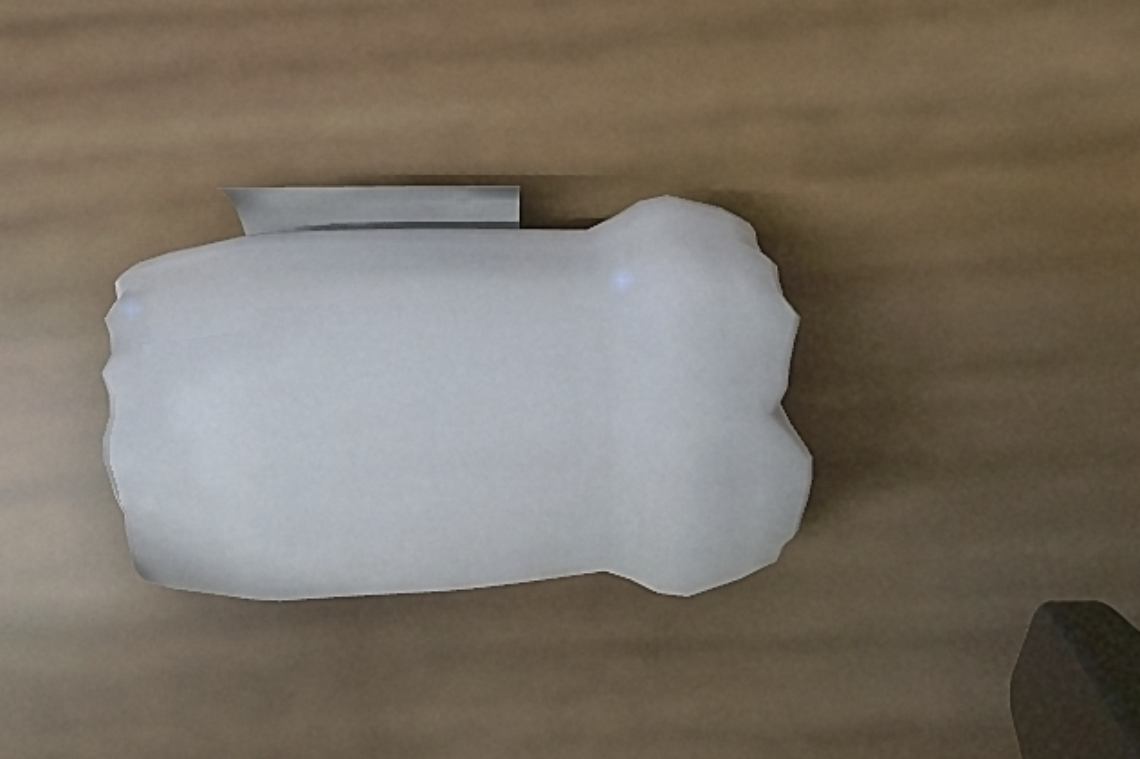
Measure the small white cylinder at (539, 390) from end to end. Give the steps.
Actual span ≈ 5.4 cm
Edge pixels: (110, 395), (786, 388)
Apparent span = √((786 - 110)² + (395 - 388)²) = 676 px
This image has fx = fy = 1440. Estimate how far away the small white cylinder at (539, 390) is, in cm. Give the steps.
Distance = focal length × actual span / apparent span = 1440 × 5.4 / 676 = 11.5 cm
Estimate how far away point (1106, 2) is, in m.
0.146
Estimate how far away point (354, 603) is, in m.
0.142
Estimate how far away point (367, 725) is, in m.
0.142
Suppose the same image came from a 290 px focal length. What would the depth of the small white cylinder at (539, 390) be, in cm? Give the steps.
Distance = focal length × actual span / apparent span = 290 × 5.4 / 676 = 2.3 cm
